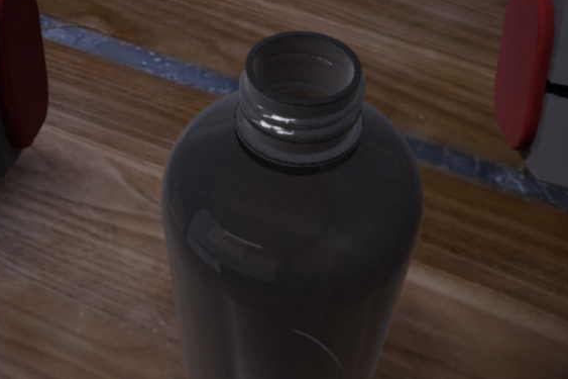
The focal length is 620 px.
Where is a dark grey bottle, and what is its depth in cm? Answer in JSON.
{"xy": [286, 311], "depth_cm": 13.9}
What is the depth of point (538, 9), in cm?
11.1
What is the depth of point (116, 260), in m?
0.293
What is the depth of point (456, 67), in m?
0.405
